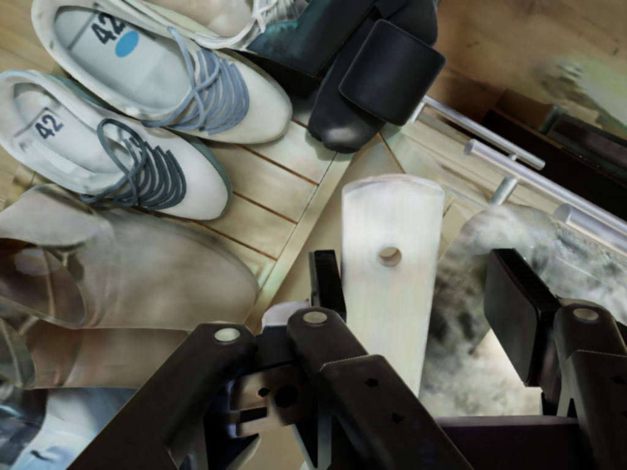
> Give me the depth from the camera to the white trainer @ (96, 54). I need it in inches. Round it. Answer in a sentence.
It's roughly 20in from the lens.
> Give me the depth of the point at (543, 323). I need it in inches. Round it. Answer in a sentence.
It's roughly 5in from the lens.
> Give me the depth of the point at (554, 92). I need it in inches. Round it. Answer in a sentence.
It's roughly 40in from the lens.
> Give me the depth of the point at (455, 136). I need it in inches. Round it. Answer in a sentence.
It's roughly 31in from the lens.
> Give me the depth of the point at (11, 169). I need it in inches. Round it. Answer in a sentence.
It's roughly 40in from the lens.
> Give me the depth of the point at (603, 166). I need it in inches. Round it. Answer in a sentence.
It's roughly 25in from the lens.
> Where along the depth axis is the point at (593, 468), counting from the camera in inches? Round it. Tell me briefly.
3in or so.
